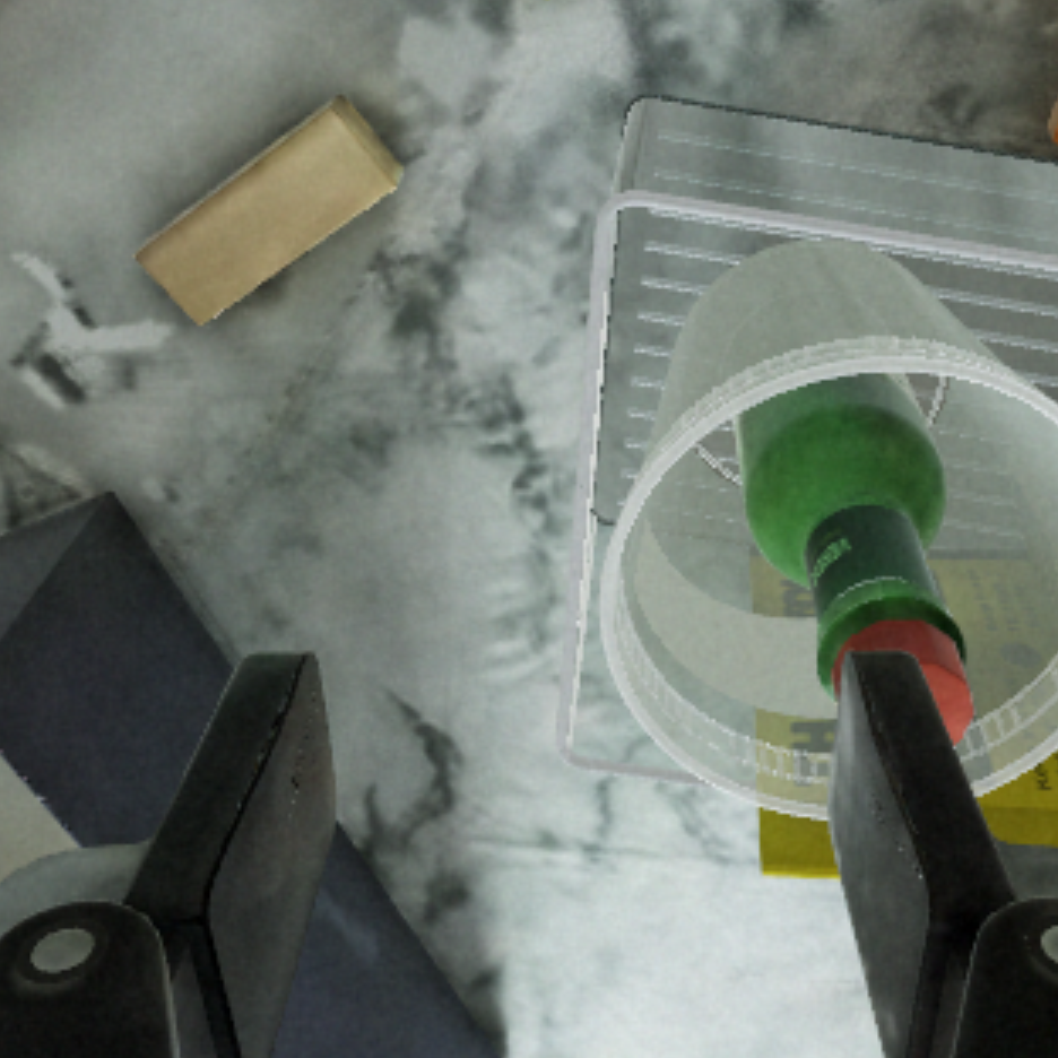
From end to end, how long is the wooden block near (313, 164)? Roughly is fine.
8 centimeters
From where this photo was taken, how far away is the wooden block near (313, 164)? Roughly is fine.
35 centimeters
